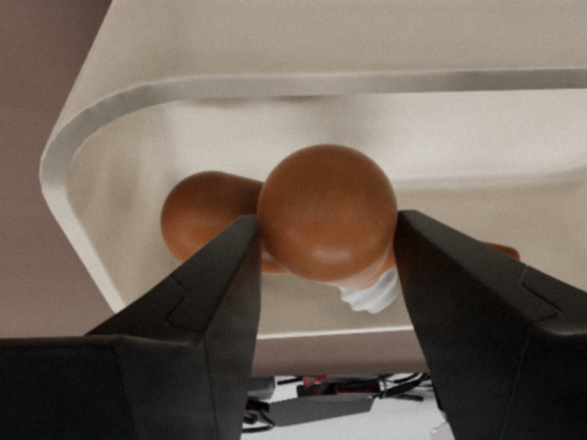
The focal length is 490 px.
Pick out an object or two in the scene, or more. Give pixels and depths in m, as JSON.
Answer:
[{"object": "orange-brown branching toy", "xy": [350, 249], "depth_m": 0.094}]

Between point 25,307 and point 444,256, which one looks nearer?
point 444,256

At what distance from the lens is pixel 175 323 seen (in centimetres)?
6.3

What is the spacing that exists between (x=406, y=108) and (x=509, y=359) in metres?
0.12

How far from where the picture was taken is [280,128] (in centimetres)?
16.9

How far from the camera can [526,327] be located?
62 millimetres

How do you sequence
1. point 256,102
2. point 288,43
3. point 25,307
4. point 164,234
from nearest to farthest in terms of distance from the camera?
point 288,43, point 164,234, point 256,102, point 25,307

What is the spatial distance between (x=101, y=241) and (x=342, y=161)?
62mm

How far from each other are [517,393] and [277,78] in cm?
5.6

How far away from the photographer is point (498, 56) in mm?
82

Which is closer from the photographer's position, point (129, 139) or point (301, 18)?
point (301, 18)

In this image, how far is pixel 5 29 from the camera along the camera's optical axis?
0.549 feet

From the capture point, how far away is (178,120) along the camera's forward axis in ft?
0.53

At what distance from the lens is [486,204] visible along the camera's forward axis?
0.661 ft

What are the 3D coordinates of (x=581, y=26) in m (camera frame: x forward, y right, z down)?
(0.090, 0.051, -0.034)

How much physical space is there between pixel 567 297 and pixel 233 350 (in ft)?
0.16

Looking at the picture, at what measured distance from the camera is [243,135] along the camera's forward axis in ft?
0.56

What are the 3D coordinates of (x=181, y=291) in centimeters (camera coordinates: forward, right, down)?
(7.1, -1.6, 1.0)
